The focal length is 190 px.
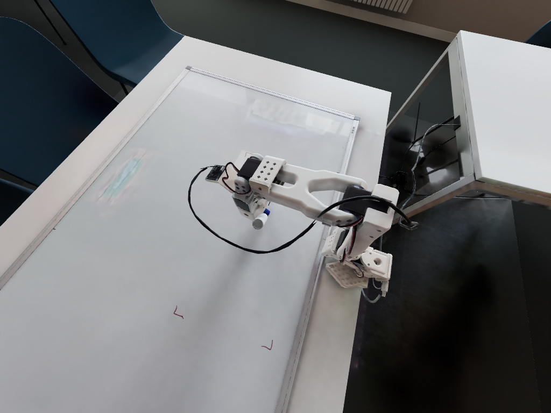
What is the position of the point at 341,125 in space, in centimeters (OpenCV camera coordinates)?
(19.9, -24.4, 55.7)

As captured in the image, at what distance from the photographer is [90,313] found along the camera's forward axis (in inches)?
13.67

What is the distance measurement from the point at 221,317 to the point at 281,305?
0.382 feet

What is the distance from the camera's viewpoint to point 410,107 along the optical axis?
1686 millimetres

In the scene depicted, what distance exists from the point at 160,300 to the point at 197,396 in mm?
170

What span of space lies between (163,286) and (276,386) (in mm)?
276

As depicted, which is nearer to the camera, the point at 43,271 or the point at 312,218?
the point at 312,218

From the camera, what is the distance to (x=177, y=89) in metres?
0.579

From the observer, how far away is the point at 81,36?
2.946 feet

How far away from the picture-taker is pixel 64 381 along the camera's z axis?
310 mm

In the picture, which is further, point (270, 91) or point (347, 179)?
point (270, 91)

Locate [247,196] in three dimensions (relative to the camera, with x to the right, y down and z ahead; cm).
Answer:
(-3.9, -1.5, 26.2)

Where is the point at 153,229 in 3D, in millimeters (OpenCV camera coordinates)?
(-270, 52, 412)

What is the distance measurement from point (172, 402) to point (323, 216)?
0.397 m

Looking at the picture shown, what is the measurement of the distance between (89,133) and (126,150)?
59.8cm

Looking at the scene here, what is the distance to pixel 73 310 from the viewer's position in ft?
1.141

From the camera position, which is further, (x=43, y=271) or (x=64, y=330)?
(x=43, y=271)

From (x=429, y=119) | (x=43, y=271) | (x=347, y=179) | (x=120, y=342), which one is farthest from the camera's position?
(x=429, y=119)

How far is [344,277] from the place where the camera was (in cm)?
37.9

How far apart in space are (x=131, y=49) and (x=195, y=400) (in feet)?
5.288

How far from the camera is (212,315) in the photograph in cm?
35.6

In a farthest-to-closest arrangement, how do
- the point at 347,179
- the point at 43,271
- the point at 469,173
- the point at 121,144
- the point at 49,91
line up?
the point at 49,91
the point at 469,173
the point at 121,144
the point at 43,271
the point at 347,179

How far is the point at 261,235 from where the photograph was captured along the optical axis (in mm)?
419
